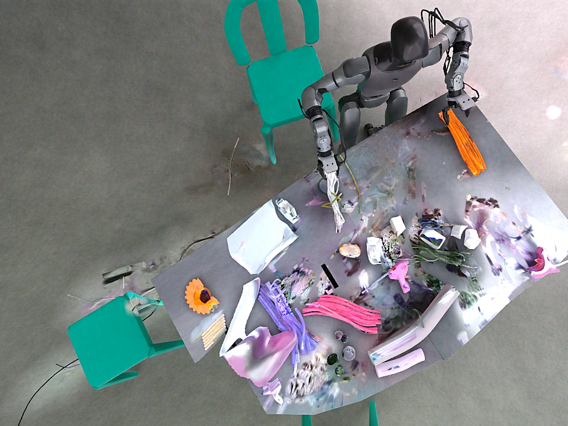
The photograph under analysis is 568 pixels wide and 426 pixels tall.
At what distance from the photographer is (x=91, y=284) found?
92.52 inches

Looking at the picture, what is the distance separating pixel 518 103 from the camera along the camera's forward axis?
226.3 centimetres

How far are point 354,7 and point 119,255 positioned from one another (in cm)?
233.3

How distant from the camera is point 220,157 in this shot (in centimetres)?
242.3

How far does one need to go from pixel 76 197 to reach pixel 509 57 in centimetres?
304.9

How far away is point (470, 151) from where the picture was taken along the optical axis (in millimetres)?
1451

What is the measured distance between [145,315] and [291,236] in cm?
130.7

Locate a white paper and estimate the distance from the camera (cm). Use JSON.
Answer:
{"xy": [265, 231], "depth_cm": 148.3}

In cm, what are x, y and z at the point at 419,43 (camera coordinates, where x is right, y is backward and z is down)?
(41.1, -106.9, -51.2)

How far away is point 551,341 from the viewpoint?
6.466ft

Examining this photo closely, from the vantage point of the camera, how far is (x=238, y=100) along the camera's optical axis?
2.493 meters

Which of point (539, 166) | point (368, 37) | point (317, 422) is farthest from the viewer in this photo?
point (368, 37)

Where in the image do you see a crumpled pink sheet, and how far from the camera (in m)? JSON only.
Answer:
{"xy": [253, 362], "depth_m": 1.361}

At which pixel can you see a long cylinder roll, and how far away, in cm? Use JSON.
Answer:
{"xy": [441, 307], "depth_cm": 132.7}

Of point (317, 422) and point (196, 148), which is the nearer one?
point (317, 422)

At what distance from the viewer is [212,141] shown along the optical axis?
245.4 cm

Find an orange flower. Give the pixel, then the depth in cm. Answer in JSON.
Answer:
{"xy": [201, 297], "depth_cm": 143.6}

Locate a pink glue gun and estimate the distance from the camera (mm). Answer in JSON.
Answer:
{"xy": [399, 268], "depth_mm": 1404}

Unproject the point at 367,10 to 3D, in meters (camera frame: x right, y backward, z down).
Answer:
(0.594, -2.518, -1.429)

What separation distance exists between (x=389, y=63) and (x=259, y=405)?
1914 mm

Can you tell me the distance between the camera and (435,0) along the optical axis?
2474 millimetres

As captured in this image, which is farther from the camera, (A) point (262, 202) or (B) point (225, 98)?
(B) point (225, 98)
